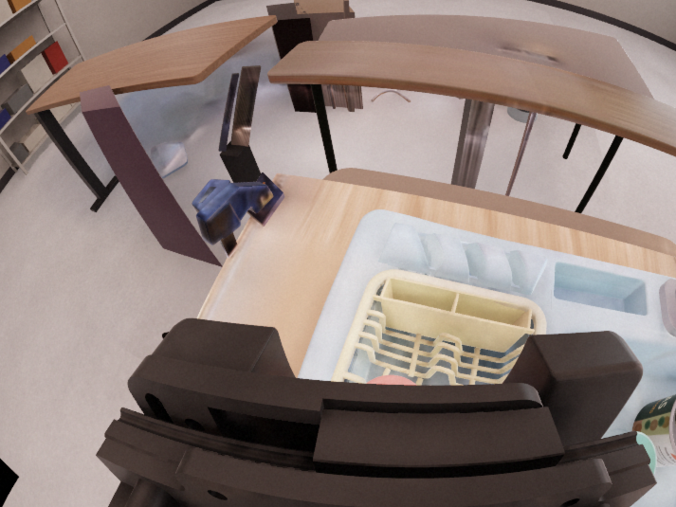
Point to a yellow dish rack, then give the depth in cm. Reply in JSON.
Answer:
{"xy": [497, 319], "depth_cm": 23.5}

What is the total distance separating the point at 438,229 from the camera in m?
0.261

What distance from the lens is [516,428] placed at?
32mm

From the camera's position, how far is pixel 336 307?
0.788 ft

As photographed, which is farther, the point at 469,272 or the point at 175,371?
the point at 469,272

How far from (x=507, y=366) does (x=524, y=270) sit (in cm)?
7.0

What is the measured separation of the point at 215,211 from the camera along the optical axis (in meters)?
0.329

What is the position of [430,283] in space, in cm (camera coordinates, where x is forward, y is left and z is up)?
(22.9, -6.5, -2.1)

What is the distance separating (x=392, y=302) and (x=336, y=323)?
4.2cm

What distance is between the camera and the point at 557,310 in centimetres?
20.7

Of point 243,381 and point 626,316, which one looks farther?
point 626,316

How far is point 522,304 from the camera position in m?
0.208

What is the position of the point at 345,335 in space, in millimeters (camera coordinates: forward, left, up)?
(227, -5, -56)

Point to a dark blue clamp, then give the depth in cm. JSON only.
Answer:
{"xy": [212, 215], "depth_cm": 32.7}

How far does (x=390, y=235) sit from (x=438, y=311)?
0.065 m

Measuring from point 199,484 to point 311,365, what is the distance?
0.645 ft

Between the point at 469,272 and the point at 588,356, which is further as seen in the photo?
the point at 469,272

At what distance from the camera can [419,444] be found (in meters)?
0.033

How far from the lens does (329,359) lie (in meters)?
0.220
